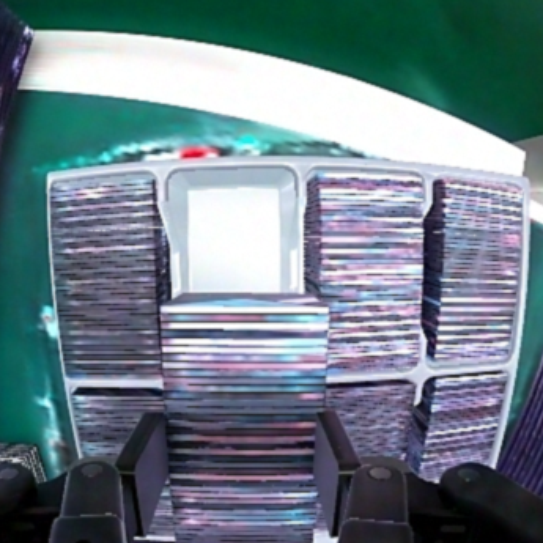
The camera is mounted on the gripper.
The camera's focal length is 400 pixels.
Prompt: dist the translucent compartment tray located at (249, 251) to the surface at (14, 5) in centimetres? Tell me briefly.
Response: From the translucent compartment tray located at (249, 251) to the surface at (14, 5) it is 25.3 centimeters.

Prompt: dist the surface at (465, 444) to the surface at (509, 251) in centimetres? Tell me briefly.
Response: From the surface at (465, 444) to the surface at (509, 251) it is 10.7 centimeters.

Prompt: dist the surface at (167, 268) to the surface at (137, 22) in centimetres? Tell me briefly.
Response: From the surface at (167, 268) to the surface at (137, 22) it is 16.5 centimeters.

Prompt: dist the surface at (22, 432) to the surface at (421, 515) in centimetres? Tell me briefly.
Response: From the surface at (22, 432) to the surface at (421, 515) it is 25.3 centimeters.

